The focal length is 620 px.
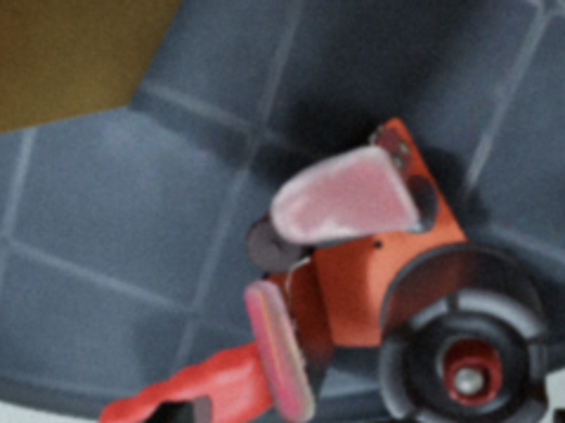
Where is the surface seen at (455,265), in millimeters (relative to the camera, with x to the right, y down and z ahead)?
(75, 24, 261)

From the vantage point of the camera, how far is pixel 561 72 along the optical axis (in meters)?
0.259

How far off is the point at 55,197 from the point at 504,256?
0.221 m

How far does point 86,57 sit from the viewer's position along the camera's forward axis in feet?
0.813

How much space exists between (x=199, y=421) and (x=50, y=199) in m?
0.133

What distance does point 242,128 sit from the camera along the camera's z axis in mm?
301

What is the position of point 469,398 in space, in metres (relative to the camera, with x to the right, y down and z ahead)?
(0.074, 0.075, 0.236)

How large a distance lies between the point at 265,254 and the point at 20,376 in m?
0.189

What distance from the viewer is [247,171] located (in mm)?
306

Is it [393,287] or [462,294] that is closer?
[462,294]

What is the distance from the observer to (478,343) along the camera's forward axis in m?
0.239

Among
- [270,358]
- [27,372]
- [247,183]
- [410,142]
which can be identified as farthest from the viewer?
[27,372]

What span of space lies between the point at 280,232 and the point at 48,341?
17.8 centimetres

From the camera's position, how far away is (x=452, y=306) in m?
0.238

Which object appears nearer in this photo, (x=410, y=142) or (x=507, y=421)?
(x=507, y=421)

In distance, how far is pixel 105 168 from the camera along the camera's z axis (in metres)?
0.323

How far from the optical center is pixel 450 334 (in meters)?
0.250
